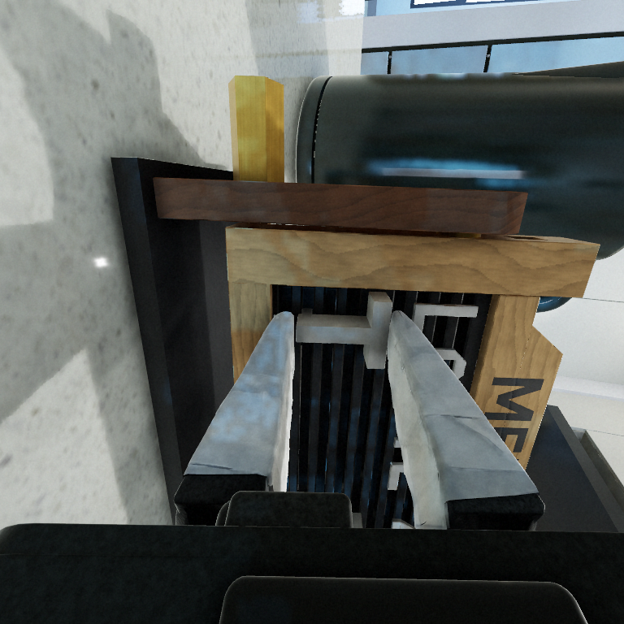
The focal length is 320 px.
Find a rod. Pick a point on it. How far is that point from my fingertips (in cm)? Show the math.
Where the fingertips would meet: pixel (340, 330), depth ≈ 11.0 cm
Rod: pixel (262, 116), depth ≈ 10.1 cm
Ahead = object depth − fingertip depth = 10.1 − 11.0 = -0.9 cm
Right of the fingertips ≈ -2.5 cm
Down from the fingertips ≈ -6.7 cm
Straight-line distance = √(ahead² + right² + down²) = √((-0.9)² + (-2.5)² + (-6.7)²) = 7.2 cm
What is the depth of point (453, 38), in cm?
129.8
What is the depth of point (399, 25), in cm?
132.6
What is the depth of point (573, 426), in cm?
153.9
